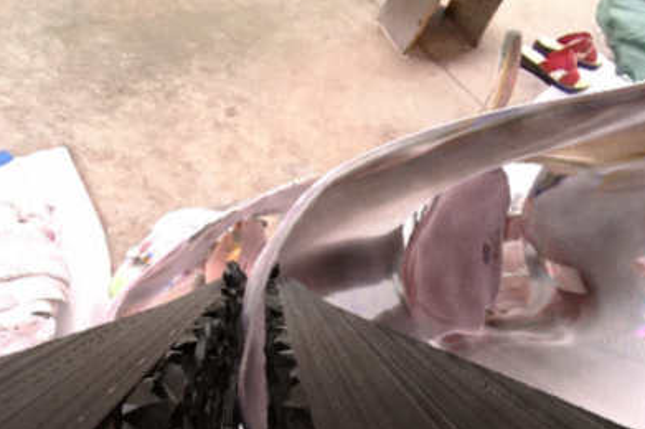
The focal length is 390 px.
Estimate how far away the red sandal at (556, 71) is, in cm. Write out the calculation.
Real size: about 11.0 cm
Edges: (555, 87), (558, 49)
Size in pixels = sqrt((558 - 555)^2 + (87 - 49)^2) = 38 px
Distance from the camera = focal length * real size / size in pixels = 390 * 11.0 / 38 = 112.9 cm
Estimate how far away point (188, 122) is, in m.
0.87
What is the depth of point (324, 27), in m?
1.15
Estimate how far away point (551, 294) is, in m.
0.21
